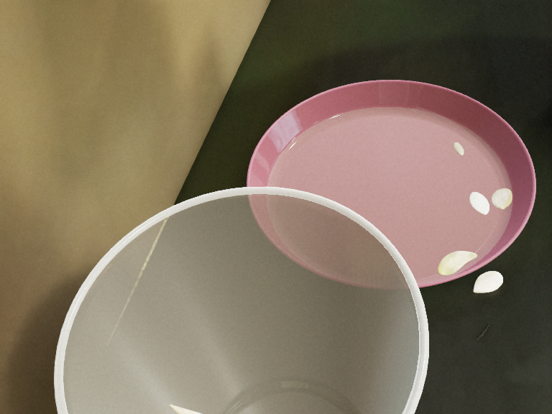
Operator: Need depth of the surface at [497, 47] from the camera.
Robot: 49.2 centimeters
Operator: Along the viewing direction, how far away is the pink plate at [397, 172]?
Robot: 41.0 centimeters
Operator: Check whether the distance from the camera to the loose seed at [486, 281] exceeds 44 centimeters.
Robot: no
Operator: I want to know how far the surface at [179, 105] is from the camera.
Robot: 41.6 centimeters
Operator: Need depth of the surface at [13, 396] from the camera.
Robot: 28.1 centimeters
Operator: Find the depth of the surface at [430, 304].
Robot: 34.7 centimeters
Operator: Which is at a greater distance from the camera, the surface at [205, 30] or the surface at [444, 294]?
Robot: the surface at [205, 30]
